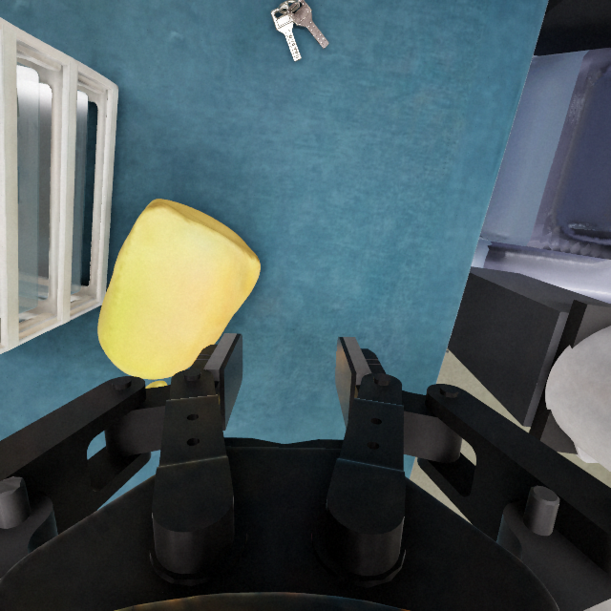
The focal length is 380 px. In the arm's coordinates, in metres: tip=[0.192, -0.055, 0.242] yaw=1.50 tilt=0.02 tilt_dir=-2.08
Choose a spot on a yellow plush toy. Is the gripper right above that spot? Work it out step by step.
Yellow plush toy: at (180, 287)
Going straight down, the gripper lands at: (299, 264)
Error right in the image: about -0.094 m
Error up in the image: about -0.008 m
Image right, in the arm's axes = (cos(yaw), sin(yaw)) = (cos(1.50), sin(1.50)) = (0.071, 0.997)
Image up, in the arm's axes = (-sin(yaw), cos(yaw)) = (-0.997, 0.071)
Move = error right * image right + error up * image up = -0.094 * (0.071, 0.997) + (-0.008) * (-0.997, 0.071) = (0.001, -0.094) m
New position = tip + move = (0.192, -0.055) + (0.001, -0.094) = (0.193, -0.149) m
Length of the move = sqrt(0.001^2 + (-0.094)^2) = 0.094 m
Lined up (within 0.02 m)? 0.094 >= 0.02, so no
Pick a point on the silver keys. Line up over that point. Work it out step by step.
Silver keys: at (285, 26)
Going straight down, the gripper lands at: (299, 264)
Error right in the image: about -0.019 m
Error up in the image: about 0.210 m
Image right, in the arm's axes = (cos(yaw), sin(yaw)) = (cos(1.50), sin(1.50)) = (0.071, 0.997)
Image up, in the arm's axes = (-sin(yaw), cos(yaw)) = (-0.997, 0.071)
Move = error right * image right + error up * image up = -0.019 * (0.071, 0.997) + 0.210 * (-0.997, 0.071) = (-0.211, -0.004) m
New position = tip + move = (0.192, -0.055) + (-0.211, -0.004) = (-0.019, -0.059) m
Length of the move = sqrt((-0.211)^2 + (-0.004)^2) = 0.211 m
Lined up to begin with (within 0.02 m)? 0.211 >= 0.02, so no
